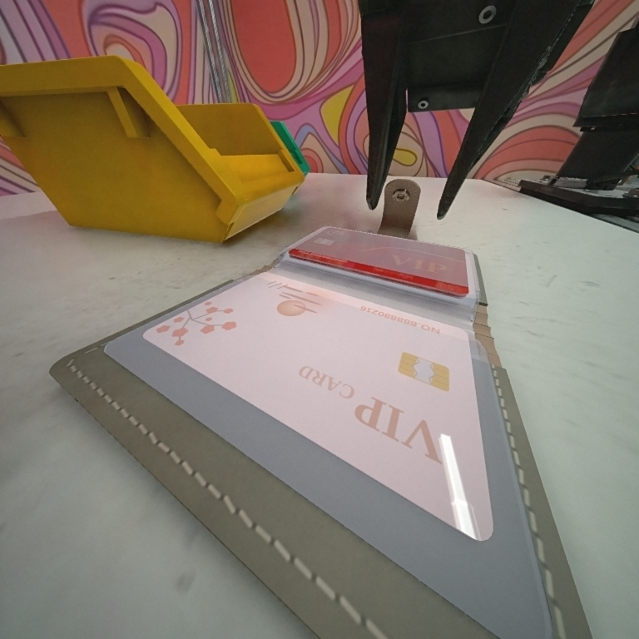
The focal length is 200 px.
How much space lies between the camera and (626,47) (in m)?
0.20

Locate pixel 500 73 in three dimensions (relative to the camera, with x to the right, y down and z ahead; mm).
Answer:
(80, -109, 87)

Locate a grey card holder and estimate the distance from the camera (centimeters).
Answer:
(385,534), 2.7 centimeters

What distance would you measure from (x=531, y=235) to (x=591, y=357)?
0.15 metres

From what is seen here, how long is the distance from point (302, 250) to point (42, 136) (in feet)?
0.57

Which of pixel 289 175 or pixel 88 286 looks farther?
pixel 289 175

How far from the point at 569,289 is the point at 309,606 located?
0.15 meters

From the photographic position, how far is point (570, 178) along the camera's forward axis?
0.27 m

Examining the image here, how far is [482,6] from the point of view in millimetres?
87

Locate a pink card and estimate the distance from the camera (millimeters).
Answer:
(418,322), 67 millimeters

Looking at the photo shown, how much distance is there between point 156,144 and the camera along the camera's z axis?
4.18 inches

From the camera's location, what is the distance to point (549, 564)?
0.087ft

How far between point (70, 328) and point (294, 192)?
0.625 feet

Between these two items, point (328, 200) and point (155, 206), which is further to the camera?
point (328, 200)

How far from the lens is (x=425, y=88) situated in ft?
0.42

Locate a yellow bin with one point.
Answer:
(232, 165)

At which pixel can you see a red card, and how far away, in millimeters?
[383, 273], 89 millimeters

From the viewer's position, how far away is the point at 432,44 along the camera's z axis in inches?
4.21

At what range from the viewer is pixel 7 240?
13.9 cm

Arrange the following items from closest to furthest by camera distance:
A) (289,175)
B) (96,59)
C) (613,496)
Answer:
(613,496) → (96,59) → (289,175)

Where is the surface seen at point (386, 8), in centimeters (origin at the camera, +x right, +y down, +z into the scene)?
(3.2, -14.8, 9.4)
